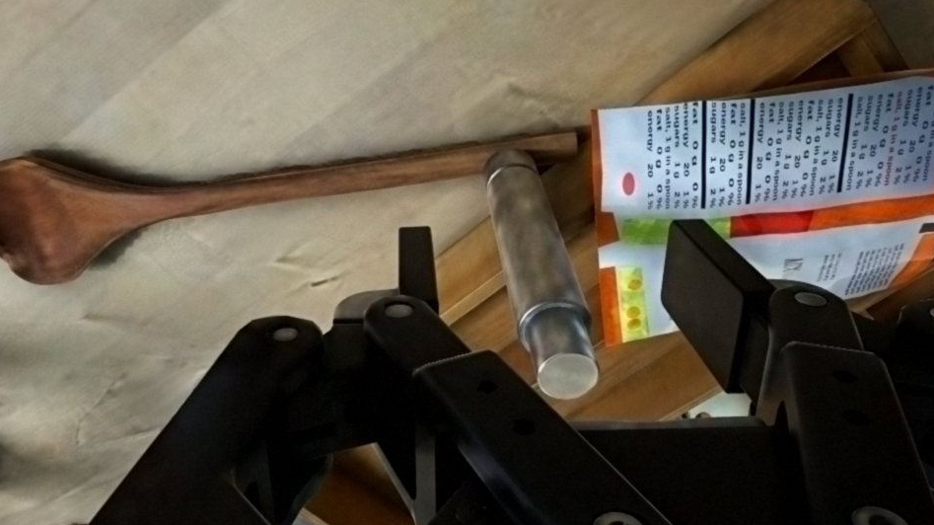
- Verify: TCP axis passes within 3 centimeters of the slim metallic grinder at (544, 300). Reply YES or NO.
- NO
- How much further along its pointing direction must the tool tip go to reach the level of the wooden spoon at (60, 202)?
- About 18.7 centimeters
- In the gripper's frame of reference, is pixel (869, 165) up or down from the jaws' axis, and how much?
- Down by 1.0 centimeters
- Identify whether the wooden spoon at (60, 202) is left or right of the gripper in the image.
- Left
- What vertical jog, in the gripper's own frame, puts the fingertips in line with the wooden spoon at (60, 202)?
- Down by 5.7 centimeters
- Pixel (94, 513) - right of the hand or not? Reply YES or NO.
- NO
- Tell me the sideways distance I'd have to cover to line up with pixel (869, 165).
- Right by 13.9 centimeters
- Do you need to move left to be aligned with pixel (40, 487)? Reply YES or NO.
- YES
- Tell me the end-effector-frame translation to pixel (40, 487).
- Left by 26.6 centimeters / down by 26.8 centimeters / forward by 22.1 centimeters
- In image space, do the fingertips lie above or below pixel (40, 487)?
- Above
